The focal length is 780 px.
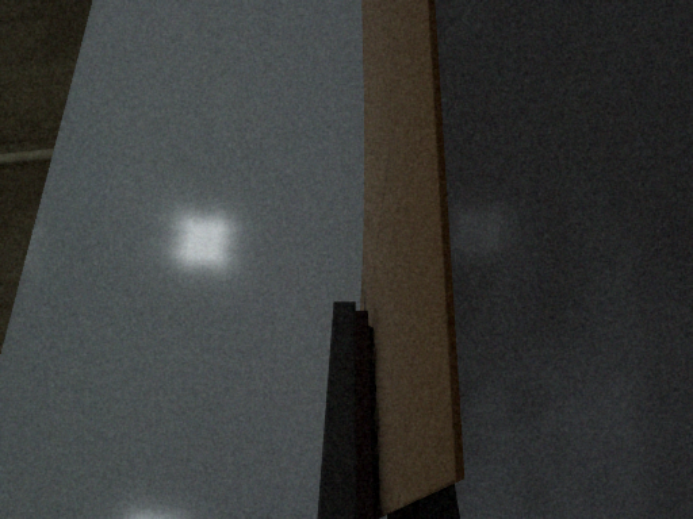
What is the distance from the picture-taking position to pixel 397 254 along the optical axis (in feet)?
0.257

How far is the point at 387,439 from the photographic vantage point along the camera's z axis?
3.55 inches

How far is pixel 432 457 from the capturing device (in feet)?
0.170

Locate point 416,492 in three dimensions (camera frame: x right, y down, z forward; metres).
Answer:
(0.005, 0.018, 0.061)

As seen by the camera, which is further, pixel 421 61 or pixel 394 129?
pixel 394 129

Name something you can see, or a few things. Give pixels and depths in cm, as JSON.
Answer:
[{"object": "unfolded cardboard box", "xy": [404, 47], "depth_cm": 7.1}]

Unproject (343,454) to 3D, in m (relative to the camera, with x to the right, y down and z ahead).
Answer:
(0.000, 0.026, 0.105)

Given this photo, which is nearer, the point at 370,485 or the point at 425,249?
the point at 425,249

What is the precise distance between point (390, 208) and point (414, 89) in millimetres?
27

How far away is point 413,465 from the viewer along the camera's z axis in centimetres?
6.3

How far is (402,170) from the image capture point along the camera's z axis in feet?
0.237

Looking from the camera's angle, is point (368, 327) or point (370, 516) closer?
point (370, 516)

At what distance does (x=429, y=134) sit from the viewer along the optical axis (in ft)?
0.173

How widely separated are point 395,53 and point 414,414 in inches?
1.50

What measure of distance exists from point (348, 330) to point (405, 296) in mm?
52

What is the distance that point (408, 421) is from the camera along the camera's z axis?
0.067 metres

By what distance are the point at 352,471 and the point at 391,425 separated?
0.021 meters

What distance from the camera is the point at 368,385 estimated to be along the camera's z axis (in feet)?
0.373
